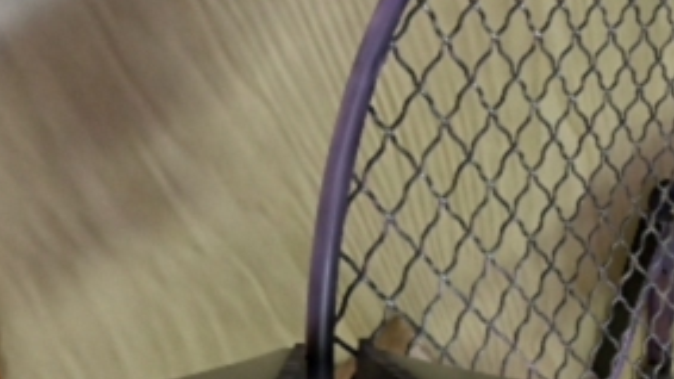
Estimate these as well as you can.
**The spot at (632, 1) and the grill rack at (315, 365): which is further from the camera? Return JSON.**
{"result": "spot at (632, 1)"}

**what is distance between the spot at (320, 313) and the grill rack at (315, 365)
In inches, please. Return JSON.**
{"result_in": 0.4}

**At what distance from the camera does the spot at (320, 270) appear? In inches, please. Return JSON.**
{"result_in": 4.9}

**Find the distance between the spot at (322, 301) and the camera. In inches, please. Return JSON.**
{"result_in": 5.0}

